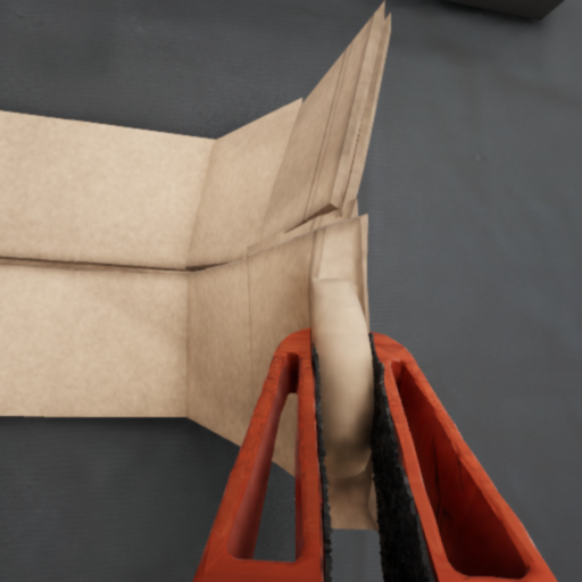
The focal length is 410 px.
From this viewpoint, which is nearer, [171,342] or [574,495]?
[171,342]

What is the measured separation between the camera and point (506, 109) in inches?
11.35

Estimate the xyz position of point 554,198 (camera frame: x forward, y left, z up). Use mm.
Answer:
(292, -186, 66)

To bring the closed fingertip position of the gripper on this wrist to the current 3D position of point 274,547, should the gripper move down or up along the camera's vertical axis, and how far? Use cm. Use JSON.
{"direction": "down", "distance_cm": 13.3}

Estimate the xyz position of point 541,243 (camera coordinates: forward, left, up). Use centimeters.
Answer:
(28.9, -17.5, 3.3)

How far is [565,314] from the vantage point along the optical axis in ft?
0.950

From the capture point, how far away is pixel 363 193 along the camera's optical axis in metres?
0.265

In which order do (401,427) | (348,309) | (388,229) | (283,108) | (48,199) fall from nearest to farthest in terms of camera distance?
(401,427), (348,309), (283,108), (48,199), (388,229)

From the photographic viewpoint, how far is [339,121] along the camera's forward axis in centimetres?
13.6

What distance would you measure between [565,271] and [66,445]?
33.7cm

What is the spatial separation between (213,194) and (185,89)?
0.074 m

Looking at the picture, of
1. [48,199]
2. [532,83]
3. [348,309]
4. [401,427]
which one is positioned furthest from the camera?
[532,83]

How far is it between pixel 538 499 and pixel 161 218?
304mm

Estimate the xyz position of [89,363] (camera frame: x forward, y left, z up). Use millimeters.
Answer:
(219, 107, -38)

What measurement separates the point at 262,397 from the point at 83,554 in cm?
22.2

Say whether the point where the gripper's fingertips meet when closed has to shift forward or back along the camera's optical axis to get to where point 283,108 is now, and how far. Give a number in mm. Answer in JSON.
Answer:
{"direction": "forward", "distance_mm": 98}

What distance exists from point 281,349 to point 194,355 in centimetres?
13.3

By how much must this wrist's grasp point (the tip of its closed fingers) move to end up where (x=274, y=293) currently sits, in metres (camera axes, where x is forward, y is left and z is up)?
(0.044, 0.018, 0.017)

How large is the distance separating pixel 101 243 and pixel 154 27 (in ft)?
0.438

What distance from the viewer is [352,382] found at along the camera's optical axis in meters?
0.083

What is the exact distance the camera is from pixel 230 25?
253mm

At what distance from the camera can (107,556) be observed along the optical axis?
0.741 feet

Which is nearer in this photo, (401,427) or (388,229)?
(401,427)

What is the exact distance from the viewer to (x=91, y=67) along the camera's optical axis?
0.236 metres

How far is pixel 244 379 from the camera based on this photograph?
0.168 m

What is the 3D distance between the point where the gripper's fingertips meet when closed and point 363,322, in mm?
15
